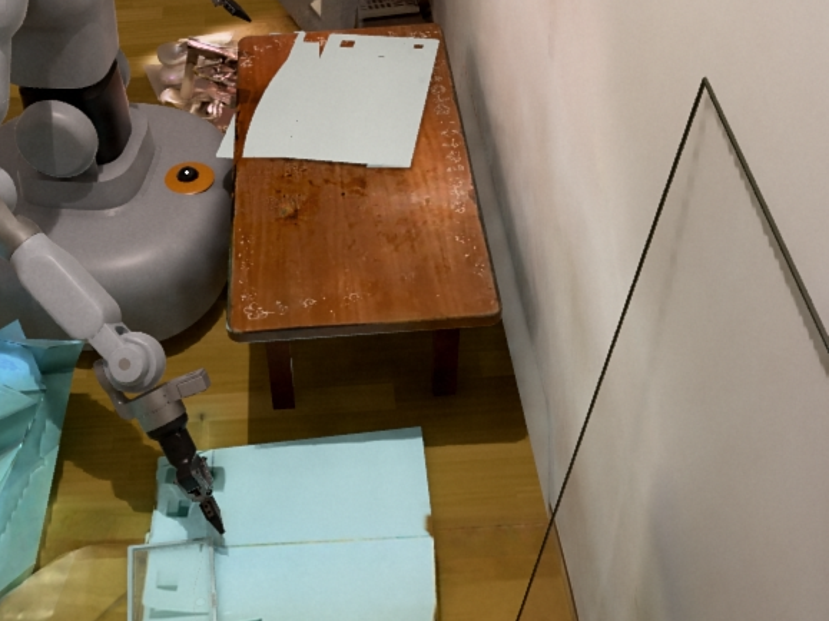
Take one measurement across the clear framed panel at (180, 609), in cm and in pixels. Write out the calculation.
Real span ≈ 13.8 cm
Edges: (127, 612), (217, 608)
Span in the image = √((217 − 127)² + (612 − 608)²) = 90 px
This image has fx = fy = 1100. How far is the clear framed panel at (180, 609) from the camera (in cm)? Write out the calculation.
Depth = focal length × real span ÷ span in the image = 1100 × 13.8 ÷ 90 = 168.7 cm
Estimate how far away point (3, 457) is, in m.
1.736
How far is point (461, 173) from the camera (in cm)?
192.2
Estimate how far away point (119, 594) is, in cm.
173.7
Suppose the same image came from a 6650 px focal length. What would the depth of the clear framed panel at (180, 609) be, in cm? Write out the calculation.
Depth = focal length × real span ÷ span in the image = 6650 × 13.8 ÷ 90 = 1019.7 cm
